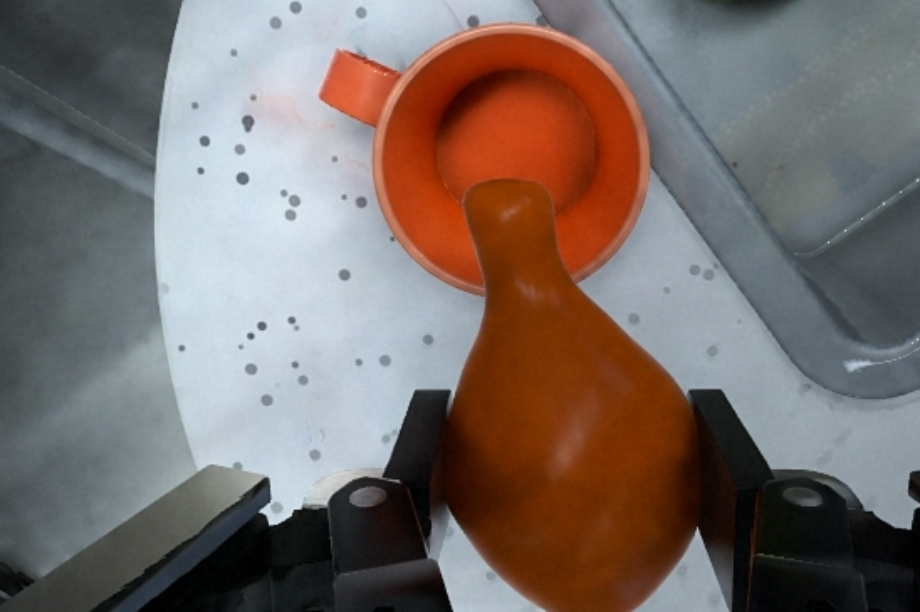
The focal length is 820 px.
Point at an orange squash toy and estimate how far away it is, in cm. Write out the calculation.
Pixel: (606, 487)
Edges: (455, 392), (688, 399)
Apparent size = √((688 - 455)² + (399 - 392)²) = 233 px
True size ≈ 4.0 cm
Distance from the camera = focal length × true size / apparent size = 820 × 4.0 / 233 = 14.1 cm
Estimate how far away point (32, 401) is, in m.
0.811
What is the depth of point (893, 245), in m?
0.257
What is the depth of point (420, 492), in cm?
11.8
